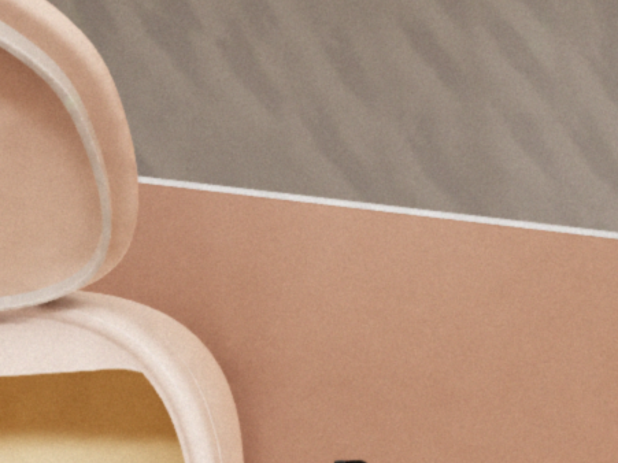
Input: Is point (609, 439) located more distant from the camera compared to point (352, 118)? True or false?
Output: False.
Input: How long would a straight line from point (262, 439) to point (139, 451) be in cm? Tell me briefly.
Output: 4.3 centimeters
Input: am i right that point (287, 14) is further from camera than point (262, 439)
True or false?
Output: True.
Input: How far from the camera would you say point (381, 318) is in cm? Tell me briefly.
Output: 31.8 centimeters, roughly.
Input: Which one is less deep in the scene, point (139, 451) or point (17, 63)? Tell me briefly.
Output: Point (17, 63) is the nearer one.
